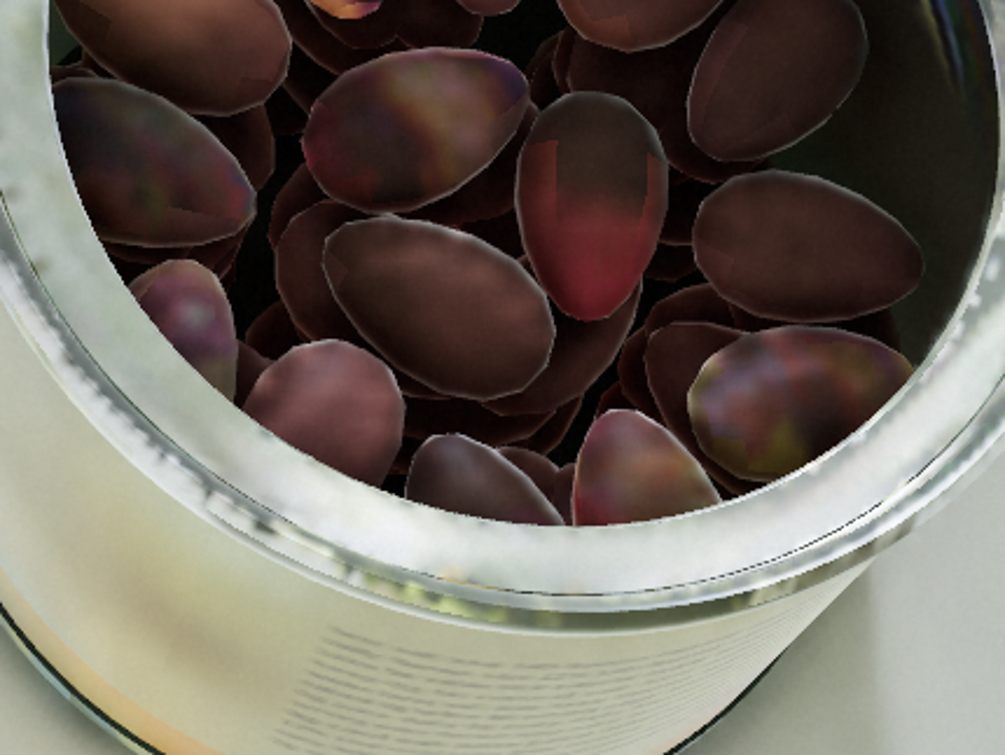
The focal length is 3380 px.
In the real world, the longest dimension of the reddish-brown oval food at 482,347 is about 1.9 centimetres.
The width of the reddish-brown oval food at 482,347 is 1.2 centimetres.
Along the camera's viewing axis, the reddish-brown oval food at 482,347 is 25.6 centimetres out.
